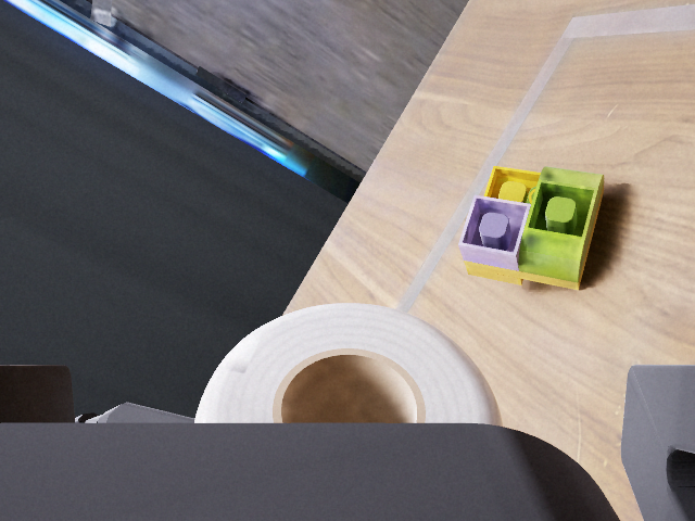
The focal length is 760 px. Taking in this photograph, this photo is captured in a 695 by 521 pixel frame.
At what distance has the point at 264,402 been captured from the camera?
0.404ft

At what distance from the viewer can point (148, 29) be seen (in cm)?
174.2

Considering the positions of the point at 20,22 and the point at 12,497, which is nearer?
the point at 12,497

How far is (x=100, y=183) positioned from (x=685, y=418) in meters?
1.781

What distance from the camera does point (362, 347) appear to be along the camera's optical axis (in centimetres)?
13.2

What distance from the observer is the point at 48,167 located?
1.713 m

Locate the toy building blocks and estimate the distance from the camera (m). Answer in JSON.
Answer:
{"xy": [533, 212], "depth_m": 0.413}

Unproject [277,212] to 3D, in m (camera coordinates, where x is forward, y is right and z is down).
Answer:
(1.887, -0.173, -0.120)

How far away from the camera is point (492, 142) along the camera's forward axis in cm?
57.5

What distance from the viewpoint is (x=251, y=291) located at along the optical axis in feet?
6.317

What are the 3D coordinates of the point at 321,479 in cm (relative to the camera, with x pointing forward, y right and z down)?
(2.4, -0.1, 0.7)

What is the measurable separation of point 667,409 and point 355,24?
1877mm

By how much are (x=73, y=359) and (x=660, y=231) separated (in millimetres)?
1688

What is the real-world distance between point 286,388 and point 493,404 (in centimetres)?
3.4

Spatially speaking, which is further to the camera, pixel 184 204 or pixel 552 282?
pixel 184 204

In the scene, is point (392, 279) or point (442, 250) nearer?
point (442, 250)

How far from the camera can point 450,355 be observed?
0.131 metres

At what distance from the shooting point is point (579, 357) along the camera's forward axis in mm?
389
